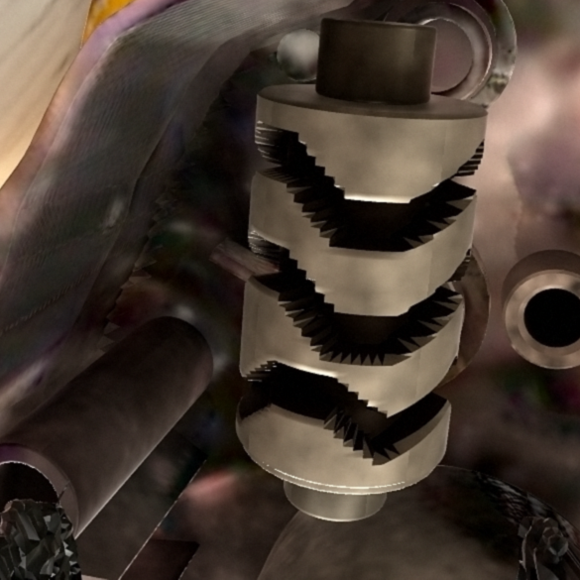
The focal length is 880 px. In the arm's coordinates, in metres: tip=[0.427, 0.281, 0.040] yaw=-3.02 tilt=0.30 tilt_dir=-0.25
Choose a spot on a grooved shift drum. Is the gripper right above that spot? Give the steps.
Grooved shift drum: pixel (386, 313)
Where the gripper would land: (370, 399)
Error right in the picture ≈ 0.002 m
Error up in the picture ≈ 0.014 m
Picture right, in the arm's axes = (cos(yaw), sin(yaw)) = (cos(-3.02), sin(-3.02)) = (-0.993, -0.121)
Picture up, in the arm's axes = (-sin(yaw), cos(yaw)) = (0.121, -0.993)
Move = error right * picture right + error up * picture up = 0.002 * (-0.993, -0.121) + 0.014 * (0.121, -0.993) = (0.000, -0.014) m
Goal = tip + move = (0.427, 0.281) + (0.000, -0.014) = (0.427, 0.267) m
Length of the move = sqrt(0.000^2 + (-0.014)^2) = 0.014 m
Lined up (within 0.02 m)? 0.014 < 0.02, so yes
